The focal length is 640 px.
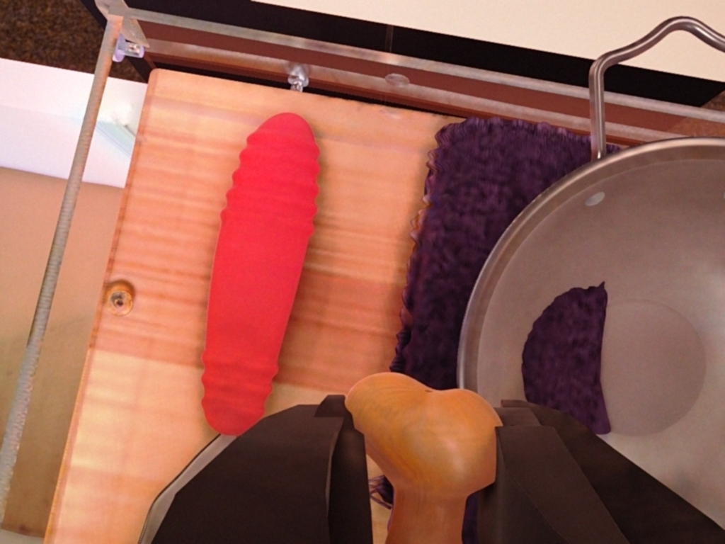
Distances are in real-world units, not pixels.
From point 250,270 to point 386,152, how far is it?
0.049 m

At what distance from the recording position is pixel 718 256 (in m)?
0.150

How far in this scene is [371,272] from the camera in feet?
0.543

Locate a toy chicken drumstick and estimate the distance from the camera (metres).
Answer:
[424, 449], 0.074 metres

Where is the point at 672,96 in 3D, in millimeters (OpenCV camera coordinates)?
(180, -102, 369)

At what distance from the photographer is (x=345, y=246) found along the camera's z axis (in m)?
0.166

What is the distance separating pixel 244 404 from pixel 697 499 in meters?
0.107

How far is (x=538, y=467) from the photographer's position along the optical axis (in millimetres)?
64

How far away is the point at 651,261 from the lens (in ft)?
0.502

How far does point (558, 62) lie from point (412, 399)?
0.322 m

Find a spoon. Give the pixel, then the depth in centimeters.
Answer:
(239, 384), 15.0 centimeters

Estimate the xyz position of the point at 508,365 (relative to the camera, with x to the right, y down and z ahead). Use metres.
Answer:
(0.034, 0.022, 0.148)

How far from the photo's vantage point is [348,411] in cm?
8.1

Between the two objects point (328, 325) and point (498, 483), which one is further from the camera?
point (328, 325)

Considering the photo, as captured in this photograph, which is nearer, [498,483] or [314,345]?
[498,483]

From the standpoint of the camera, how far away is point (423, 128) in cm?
17.0

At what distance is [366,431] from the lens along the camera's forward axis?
3.12 inches

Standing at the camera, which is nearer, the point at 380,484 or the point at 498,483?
the point at 498,483

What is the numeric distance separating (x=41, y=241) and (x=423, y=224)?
7.56 inches
